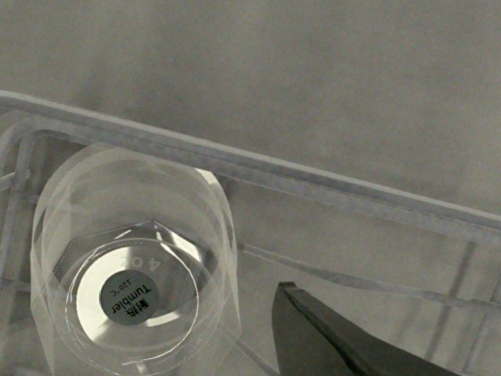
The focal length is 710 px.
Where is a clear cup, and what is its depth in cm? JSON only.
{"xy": [133, 249], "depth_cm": 16.0}
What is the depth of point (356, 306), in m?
0.274
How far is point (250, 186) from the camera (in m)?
0.255
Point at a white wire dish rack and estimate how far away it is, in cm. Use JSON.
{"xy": [147, 137], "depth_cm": 12.7}
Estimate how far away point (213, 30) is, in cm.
23.7
